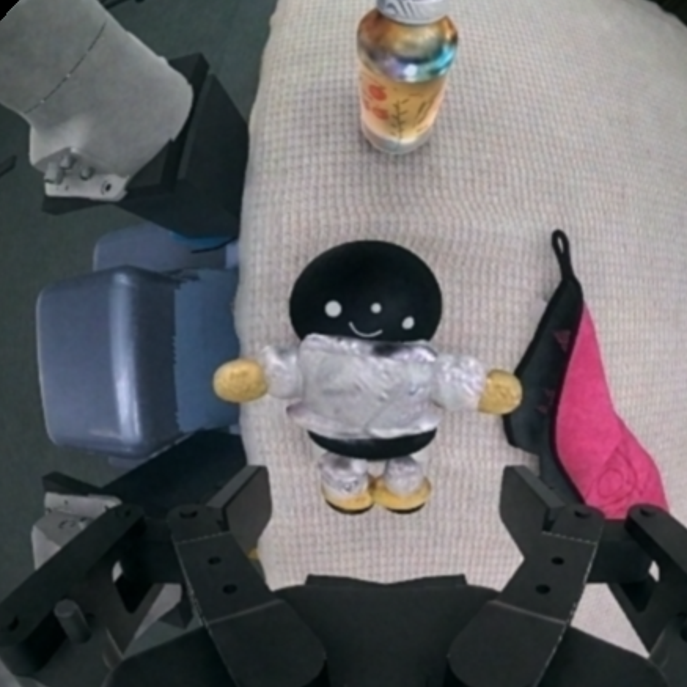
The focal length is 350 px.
- camera range to pixel (414, 450) (inches): 7.6
- 3D dist pixel (318, 378) to pixel (626, 310) (inches): 12.1
- less depth (pixel (462, 398) vs pixel (261, 205)): pixel (462, 398)
